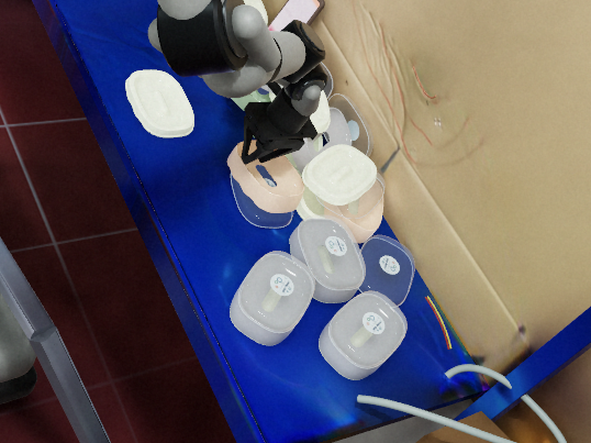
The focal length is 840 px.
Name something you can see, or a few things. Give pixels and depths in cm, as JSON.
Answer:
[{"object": "cream insert", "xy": [177, 120], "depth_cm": 137.9}]

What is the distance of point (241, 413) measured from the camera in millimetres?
1112

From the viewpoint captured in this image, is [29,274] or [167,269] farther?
[29,274]

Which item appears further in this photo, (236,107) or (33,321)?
(236,107)

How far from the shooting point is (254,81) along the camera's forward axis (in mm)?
867

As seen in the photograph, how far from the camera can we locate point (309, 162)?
1.379 meters

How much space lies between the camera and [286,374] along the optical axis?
1170mm

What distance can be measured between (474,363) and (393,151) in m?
0.365

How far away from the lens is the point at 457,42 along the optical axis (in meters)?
1.244

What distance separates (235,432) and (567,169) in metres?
0.566

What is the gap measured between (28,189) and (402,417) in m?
1.078

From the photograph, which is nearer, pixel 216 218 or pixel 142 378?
pixel 216 218

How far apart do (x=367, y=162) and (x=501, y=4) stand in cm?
35.0

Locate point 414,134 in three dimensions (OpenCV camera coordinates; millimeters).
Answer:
(192, -140, 1348)

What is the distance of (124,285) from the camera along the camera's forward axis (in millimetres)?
1850

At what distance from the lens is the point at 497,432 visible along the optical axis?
1256mm

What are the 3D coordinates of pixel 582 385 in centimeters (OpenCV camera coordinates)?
(39.7, 22.6, 116.2)

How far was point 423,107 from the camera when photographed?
4.339ft
